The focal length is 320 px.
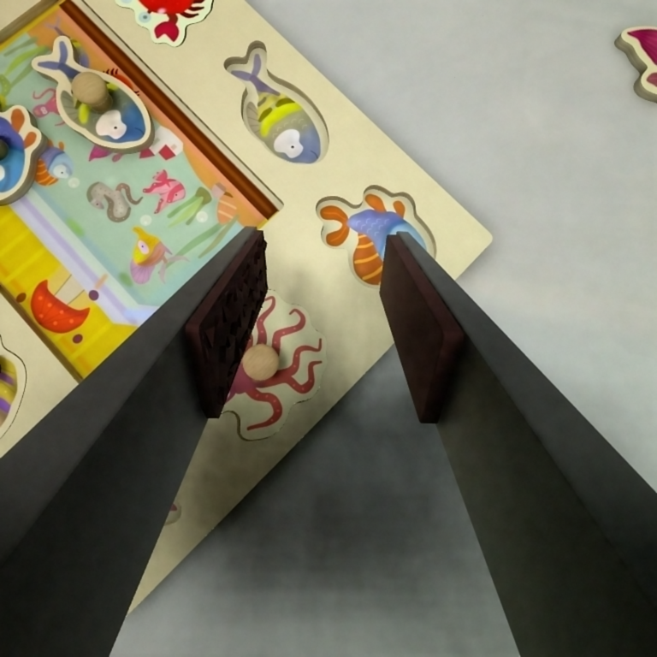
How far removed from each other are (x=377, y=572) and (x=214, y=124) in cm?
19.9

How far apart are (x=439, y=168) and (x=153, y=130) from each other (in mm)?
130

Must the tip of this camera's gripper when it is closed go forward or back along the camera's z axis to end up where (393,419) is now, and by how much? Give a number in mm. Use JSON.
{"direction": "forward", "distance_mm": 35}

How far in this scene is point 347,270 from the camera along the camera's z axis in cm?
13.2

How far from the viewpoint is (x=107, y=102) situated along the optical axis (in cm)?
13.7

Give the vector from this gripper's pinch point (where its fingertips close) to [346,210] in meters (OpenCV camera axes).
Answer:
(0.009, -0.032, 0.042)

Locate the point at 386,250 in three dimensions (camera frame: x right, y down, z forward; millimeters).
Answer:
(17, -23, 92)

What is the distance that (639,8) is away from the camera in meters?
0.156

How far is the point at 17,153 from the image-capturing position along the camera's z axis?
0.445ft

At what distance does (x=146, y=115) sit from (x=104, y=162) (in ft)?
0.090

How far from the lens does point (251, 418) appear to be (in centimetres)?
12.4

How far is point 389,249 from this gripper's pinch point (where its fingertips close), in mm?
20

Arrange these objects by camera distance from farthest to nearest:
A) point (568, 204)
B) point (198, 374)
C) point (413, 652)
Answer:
point (568, 204)
point (413, 652)
point (198, 374)

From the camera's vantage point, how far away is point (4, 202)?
135mm

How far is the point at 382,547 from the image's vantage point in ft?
0.411

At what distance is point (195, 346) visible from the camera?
47 mm

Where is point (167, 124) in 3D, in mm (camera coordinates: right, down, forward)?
(-73, -92, 143)

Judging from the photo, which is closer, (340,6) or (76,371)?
(76,371)

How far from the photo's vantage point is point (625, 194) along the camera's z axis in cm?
14.5

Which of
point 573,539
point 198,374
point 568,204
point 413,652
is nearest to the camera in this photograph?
point 573,539

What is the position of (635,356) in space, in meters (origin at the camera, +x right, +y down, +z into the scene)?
(0.132, 0.012, 0.136)

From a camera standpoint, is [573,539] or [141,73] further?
[141,73]

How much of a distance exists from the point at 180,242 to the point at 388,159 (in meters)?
0.097

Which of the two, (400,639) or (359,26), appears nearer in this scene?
(400,639)

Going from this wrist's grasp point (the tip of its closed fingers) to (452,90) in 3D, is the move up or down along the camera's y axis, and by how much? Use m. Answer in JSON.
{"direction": "up", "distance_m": 0.093}

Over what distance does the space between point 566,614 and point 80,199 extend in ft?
0.616

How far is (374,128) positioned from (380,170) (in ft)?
0.065
